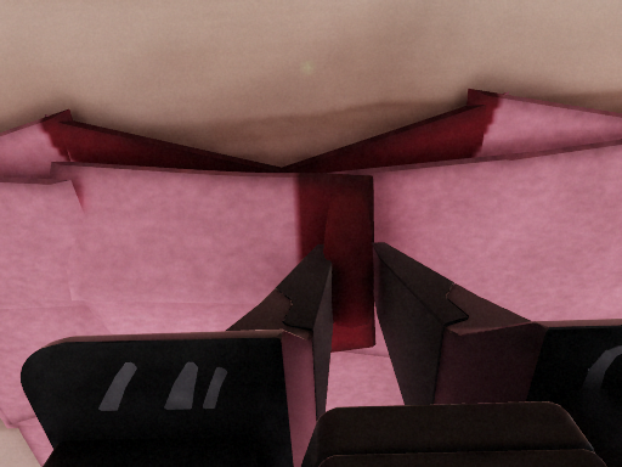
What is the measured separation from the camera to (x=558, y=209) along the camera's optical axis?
0.133m

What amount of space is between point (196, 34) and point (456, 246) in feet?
0.373

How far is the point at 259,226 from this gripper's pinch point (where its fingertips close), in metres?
0.029

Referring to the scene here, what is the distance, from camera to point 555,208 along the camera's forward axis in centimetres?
13.3

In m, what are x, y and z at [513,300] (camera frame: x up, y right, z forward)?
(-0.027, 0.082, 0.151)

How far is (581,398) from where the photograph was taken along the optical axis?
3.9 centimetres

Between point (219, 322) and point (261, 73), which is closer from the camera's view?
point (261, 73)

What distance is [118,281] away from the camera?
13.1 centimetres

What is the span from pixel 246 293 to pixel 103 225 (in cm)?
5.4

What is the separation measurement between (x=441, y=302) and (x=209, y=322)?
0.319ft

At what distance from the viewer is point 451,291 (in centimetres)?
7.5

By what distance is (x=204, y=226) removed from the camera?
122 mm

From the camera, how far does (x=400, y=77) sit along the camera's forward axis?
0.400 ft

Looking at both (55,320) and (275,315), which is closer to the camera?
(275,315)

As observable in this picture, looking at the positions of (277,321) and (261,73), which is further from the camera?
(261,73)

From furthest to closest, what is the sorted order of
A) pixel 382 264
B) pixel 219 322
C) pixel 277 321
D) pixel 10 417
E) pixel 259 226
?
pixel 10 417
pixel 219 322
pixel 259 226
pixel 382 264
pixel 277 321

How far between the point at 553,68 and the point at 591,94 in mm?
17

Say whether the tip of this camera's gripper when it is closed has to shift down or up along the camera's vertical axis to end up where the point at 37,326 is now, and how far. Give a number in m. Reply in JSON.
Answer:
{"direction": "down", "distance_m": 0.029}

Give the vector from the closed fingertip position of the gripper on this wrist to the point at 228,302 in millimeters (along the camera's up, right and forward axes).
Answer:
(-15, -39, 14)

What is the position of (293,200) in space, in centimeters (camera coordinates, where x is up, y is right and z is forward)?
(1.0, -0.5, 11.3)

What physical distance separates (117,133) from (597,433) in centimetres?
13.8

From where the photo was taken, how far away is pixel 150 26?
114 millimetres

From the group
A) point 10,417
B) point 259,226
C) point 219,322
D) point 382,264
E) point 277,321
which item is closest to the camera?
point 277,321

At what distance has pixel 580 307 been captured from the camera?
0.153 m

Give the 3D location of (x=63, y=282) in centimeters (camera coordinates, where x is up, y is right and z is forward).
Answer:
(-1.8, -9.1, 13.8)

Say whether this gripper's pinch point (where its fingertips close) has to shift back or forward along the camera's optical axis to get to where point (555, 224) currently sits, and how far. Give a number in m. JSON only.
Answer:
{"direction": "forward", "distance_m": 0.023}

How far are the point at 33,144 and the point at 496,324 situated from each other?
14.5cm
